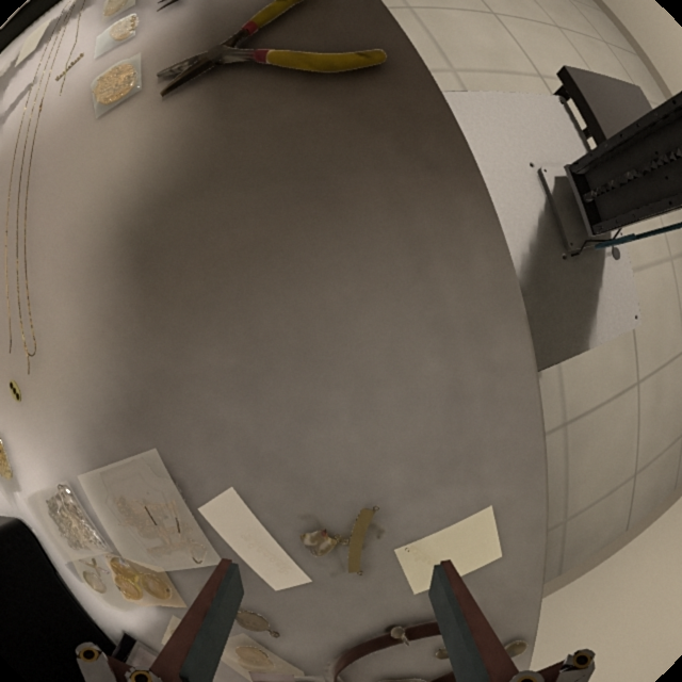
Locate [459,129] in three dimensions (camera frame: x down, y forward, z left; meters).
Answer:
(-0.102, 0.123, -0.057)

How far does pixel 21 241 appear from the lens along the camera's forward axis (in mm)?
124

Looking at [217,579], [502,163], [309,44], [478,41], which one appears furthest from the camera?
[478,41]

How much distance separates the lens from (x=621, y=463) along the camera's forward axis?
0.911 m

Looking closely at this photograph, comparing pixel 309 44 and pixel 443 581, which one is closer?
pixel 443 581

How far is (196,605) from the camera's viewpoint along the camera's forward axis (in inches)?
2.92

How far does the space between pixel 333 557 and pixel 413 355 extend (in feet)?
0.351

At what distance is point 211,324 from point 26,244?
15.2 centimetres

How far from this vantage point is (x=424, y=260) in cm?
12.7

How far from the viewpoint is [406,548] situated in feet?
0.429

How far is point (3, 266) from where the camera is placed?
12.4 centimetres

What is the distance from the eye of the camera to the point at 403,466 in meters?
0.131

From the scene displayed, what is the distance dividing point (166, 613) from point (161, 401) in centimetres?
15.9

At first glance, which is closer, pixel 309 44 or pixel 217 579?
pixel 217 579

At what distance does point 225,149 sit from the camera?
0.405 feet

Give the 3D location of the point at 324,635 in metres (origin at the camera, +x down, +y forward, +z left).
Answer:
(0.180, 0.136, 0.010)

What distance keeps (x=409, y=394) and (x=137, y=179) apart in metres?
0.166
